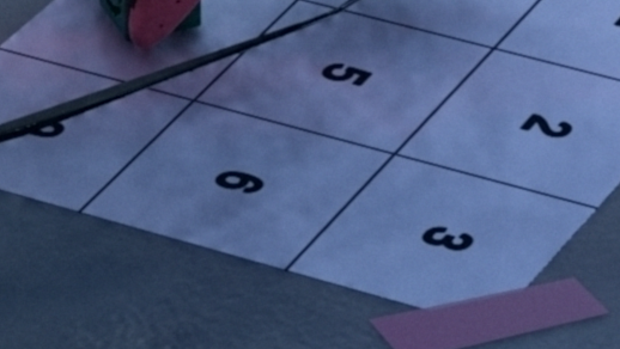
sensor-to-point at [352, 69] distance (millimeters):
1169
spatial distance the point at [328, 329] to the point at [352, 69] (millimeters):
121
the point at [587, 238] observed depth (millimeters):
1101
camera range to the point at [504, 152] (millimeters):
1134
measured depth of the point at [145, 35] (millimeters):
1168
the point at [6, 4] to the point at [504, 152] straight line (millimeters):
154
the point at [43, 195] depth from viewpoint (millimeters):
1118
